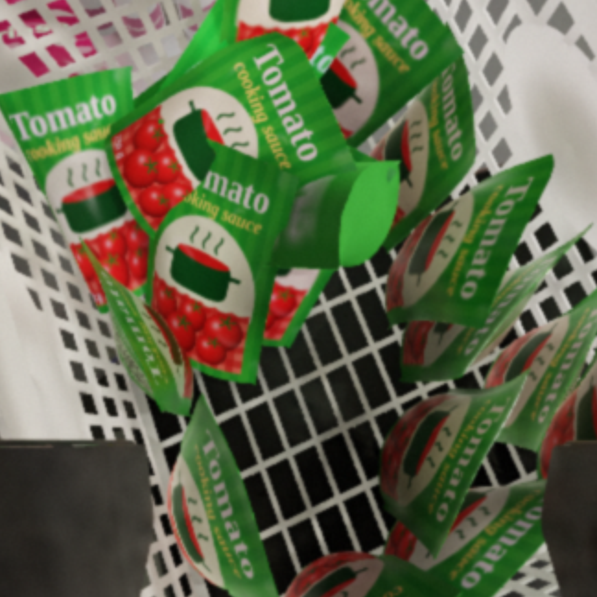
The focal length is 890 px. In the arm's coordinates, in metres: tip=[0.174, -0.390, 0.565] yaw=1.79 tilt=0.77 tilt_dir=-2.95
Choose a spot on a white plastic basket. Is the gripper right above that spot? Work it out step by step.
White plastic basket: at (540, 72)
Going straight down, the gripper lands at: (291, 475)
Gap right in the image: about 0.137 m
Gap up in the image: about 0.214 m
Image right, in the arm's axes = (cos(yaw), sin(yaw)) = (cos(1.79), sin(1.79)) = (-0.217, 0.976)
Image up, in the arm's axes = (-sin(yaw), cos(yaw)) = (-0.976, -0.217)
Move = gap right * image right + gap up * image up = 0.137 * (-0.217, 0.976) + 0.214 * (-0.976, -0.217) = (-0.239, 0.087) m
Target = tip + move = (0.174, -0.390) + (-0.239, 0.087) = (-0.065, -0.303) m
Length of the move = sqrt((-0.239)^2 + 0.087^2) = 0.254 m
Lined up (within 0.02 m)? 0.254 >= 0.02, so no
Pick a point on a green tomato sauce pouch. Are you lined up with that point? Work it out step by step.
Green tomato sauce pouch: at (148, 349)
Going straight down, the gripper lands at: (291, 475)
Gap right in the image: about -0.086 m
Gap up in the image: about 0.070 m
Image right, in the arm's axes = (cos(yaw), sin(yaw)) = (cos(1.79), sin(1.79)) = (-0.217, 0.976)
Image up, in the arm's axes = (-sin(yaw), cos(yaw)) = (-0.976, -0.217)
Move = gap right * image right + gap up * image up = -0.086 * (-0.217, 0.976) + 0.070 * (-0.976, -0.217) = (-0.050, -0.099) m
Target = tip + move = (0.174, -0.390) + (-0.050, -0.099) = (0.124, -0.489) m
Length of the move = sqrt((-0.050)^2 + (-0.099)^2) = 0.111 m
Lined up (within 0.02 m)? 0.111 >= 0.02, so no
